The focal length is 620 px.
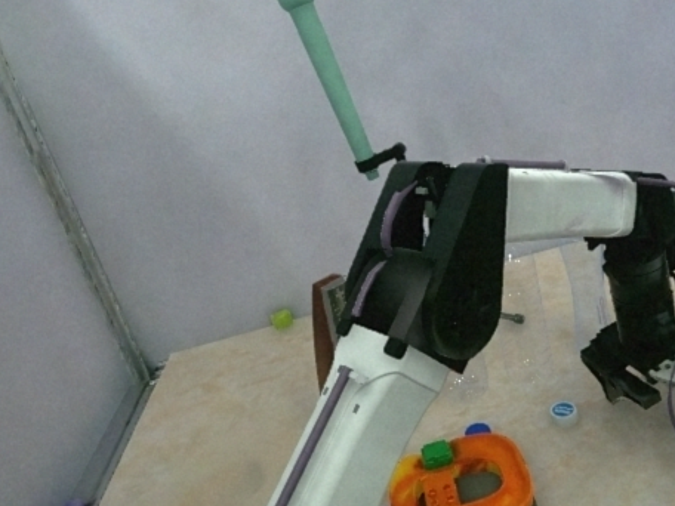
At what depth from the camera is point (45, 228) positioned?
99.8 centimetres

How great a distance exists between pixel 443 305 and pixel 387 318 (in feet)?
0.16

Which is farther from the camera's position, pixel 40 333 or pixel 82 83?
pixel 82 83

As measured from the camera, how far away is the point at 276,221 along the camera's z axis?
1086mm

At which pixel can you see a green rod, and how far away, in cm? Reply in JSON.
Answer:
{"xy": [318, 46], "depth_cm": 78.2}

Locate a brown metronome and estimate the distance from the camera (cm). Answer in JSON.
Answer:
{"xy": [321, 354], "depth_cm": 77.1}

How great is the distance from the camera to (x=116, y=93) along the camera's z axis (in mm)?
1010

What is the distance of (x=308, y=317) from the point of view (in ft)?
3.75

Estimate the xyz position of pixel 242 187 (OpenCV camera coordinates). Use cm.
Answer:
(-15.6, -11.1, 106.5)

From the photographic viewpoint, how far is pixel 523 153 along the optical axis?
1.05 m

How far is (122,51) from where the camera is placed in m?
0.99

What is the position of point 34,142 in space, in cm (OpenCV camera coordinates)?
(-45.1, -16.8, 99.8)

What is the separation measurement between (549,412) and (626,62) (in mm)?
638

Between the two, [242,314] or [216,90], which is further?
[242,314]

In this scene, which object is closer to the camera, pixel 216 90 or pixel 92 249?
pixel 216 90

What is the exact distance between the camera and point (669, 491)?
557 mm

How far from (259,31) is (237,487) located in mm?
659

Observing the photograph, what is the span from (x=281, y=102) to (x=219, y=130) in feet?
0.36

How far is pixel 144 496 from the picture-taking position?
2.640 feet
